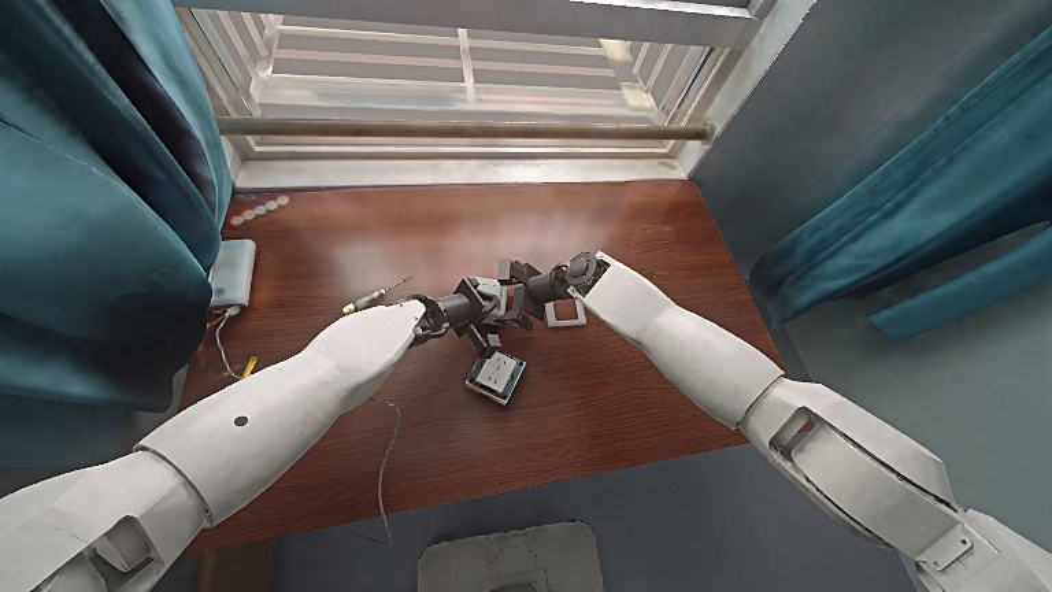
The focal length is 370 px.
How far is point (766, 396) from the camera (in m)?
0.426
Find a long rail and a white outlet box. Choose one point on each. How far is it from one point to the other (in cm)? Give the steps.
Long rail: pixel (656, 132), depth ≈ 91.0 cm
White outlet box: pixel (499, 380), depth ≈ 68.9 cm
Difference in the image plane ≈ 67.9 cm
Depth difference = 91.0 − 68.9 = 22.1 cm
Distance = √(difference in the image plane² + depth difference²) = √(67.9² + 22.1²) = 71.4 cm
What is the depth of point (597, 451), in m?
0.696
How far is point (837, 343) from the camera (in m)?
1.544
